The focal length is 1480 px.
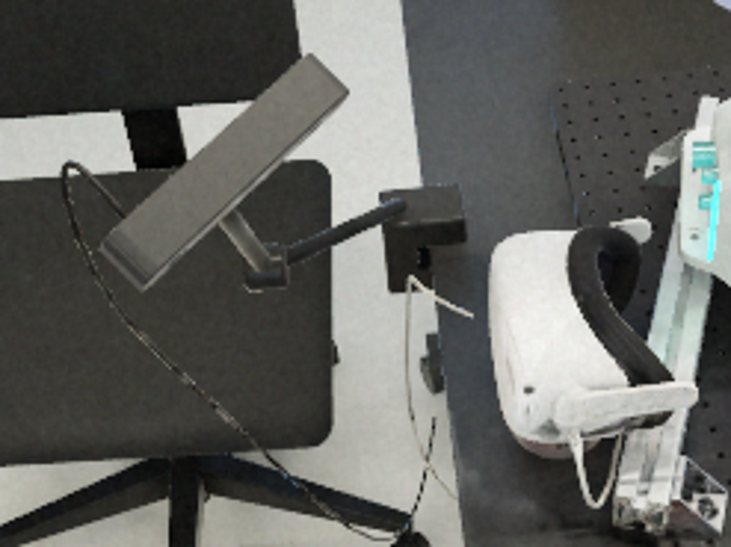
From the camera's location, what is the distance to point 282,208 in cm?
182.3

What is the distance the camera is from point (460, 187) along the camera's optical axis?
1.343 metres

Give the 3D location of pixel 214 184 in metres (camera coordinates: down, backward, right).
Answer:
(-0.050, -0.833, -0.085)

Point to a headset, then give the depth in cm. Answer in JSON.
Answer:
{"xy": [548, 391], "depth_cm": 103.0}

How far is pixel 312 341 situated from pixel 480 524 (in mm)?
576

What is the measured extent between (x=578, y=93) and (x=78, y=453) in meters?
0.665

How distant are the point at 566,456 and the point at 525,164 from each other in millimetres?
358

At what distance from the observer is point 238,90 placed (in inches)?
70.74

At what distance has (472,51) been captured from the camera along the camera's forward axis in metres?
1.530

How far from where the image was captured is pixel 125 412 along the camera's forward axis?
5.311 feet

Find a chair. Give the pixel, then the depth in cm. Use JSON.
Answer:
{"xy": [146, 4], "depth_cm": 170.3}

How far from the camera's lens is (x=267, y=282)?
1119 millimetres

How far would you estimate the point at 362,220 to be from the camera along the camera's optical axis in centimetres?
125.6

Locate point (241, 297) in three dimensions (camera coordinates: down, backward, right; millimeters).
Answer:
(27, -1725, -144)

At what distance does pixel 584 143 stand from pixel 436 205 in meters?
0.172

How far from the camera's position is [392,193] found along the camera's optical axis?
134.2 cm
